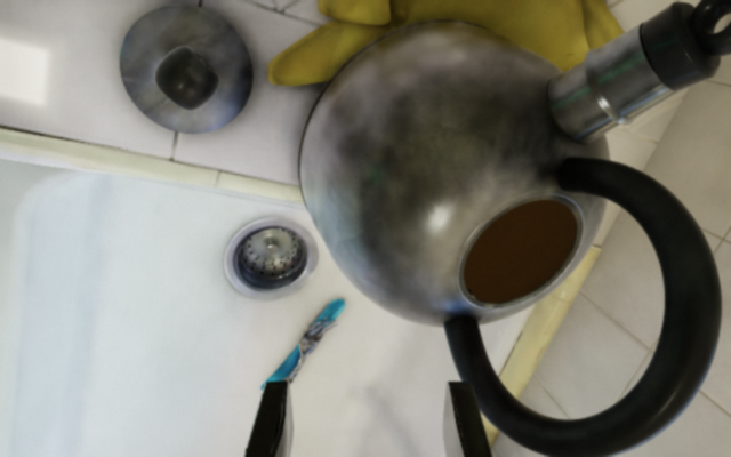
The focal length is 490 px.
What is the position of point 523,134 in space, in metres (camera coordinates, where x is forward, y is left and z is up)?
(0.237, -0.077, 0.046)

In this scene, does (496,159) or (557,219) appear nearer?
(496,159)

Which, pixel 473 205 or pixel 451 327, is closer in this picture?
pixel 473 205

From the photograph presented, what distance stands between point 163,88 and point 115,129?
0.224 ft

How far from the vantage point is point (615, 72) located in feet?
0.716

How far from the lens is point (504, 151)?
0.235m

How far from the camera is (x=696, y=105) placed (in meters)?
0.417

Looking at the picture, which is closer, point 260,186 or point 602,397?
point 260,186

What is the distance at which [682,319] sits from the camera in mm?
183

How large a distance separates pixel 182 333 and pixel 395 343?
28.1cm

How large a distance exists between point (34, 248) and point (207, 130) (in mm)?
167

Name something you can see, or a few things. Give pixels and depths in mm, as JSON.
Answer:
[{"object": "fork", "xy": [305, 349], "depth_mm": 639}, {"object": "kettle lid", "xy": [161, 72], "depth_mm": 256}]

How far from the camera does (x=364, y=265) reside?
27.2 centimetres

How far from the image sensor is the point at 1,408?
388 millimetres

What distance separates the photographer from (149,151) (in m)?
0.315

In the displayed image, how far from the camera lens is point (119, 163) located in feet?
1.029

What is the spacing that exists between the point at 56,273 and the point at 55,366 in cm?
12.7

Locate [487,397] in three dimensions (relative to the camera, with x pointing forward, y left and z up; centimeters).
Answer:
(25.4, -6.3, -8.8)
